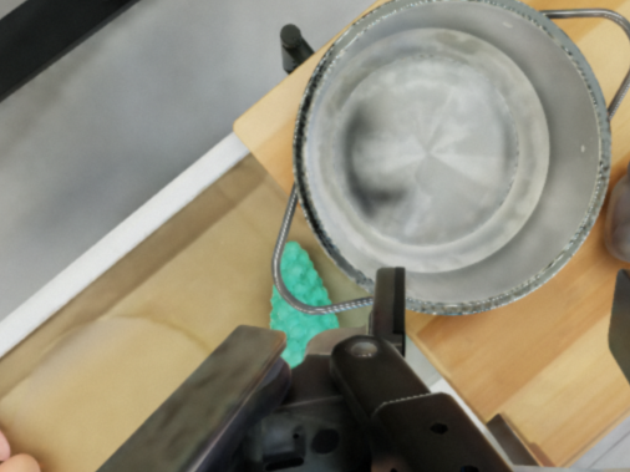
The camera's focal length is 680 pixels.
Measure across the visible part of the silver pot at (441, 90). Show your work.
Actual span ≈ 12.8 cm
Edge pixels: (293, 133), (607, 187)
Apparent span = √((607 − 293)² + (187 − 133)²) = 319 px
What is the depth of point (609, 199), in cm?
34.1
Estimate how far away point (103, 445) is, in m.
0.42
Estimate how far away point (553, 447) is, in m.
0.36
